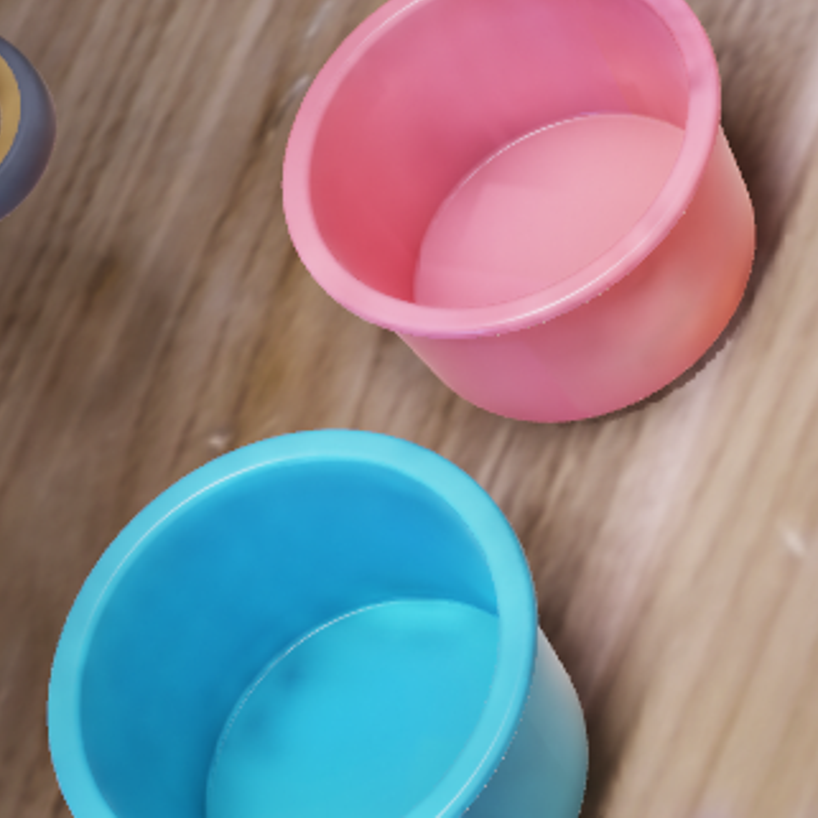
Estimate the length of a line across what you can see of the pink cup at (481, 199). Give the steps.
True size ~ 6.7 cm
Edge pixels: (296, 245), (726, 139)
Apparent size = sqrt((726 - 296)**2 + (245 - 139)**2) = 443 px
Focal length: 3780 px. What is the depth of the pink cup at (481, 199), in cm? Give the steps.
Distance from the camera = focal length * true size / apparent size = 3780 * 6.7 / 443 = 57.2 cm
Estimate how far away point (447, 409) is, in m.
0.596
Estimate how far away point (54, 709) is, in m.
0.543
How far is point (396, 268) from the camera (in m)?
0.602
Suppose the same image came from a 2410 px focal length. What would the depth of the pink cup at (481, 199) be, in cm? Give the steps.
Distance from the camera = focal length * true size / apparent size = 2410 * 6.7 / 443 = 36.4 cm
